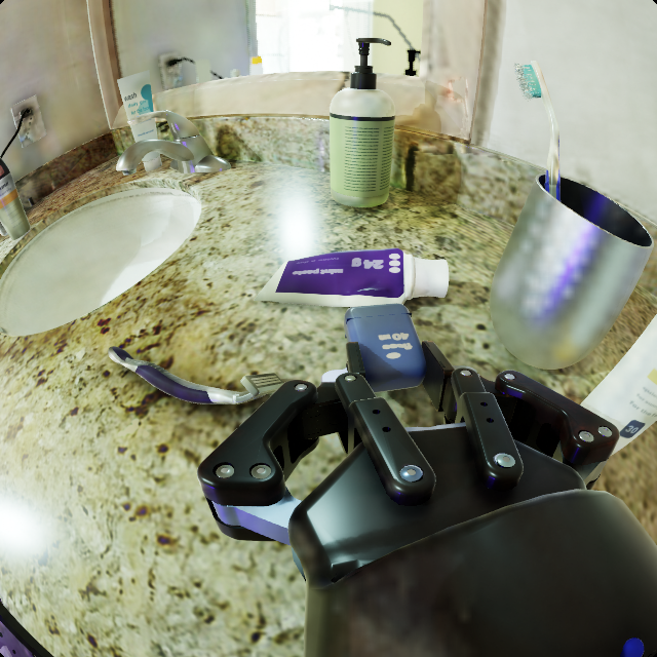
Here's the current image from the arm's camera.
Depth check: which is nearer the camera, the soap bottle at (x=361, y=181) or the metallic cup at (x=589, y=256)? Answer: The metallic cup.
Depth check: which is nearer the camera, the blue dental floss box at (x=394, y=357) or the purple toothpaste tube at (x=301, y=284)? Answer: The blue dental floss box.
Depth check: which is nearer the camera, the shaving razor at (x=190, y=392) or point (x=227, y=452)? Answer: Point (x=227, y=452).
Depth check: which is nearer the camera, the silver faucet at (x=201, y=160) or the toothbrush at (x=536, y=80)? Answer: The toothbrush.
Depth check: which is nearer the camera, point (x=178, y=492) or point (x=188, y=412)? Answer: Point (x=178, y=492).
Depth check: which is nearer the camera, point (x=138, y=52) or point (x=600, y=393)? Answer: Point (x=600, y=393).
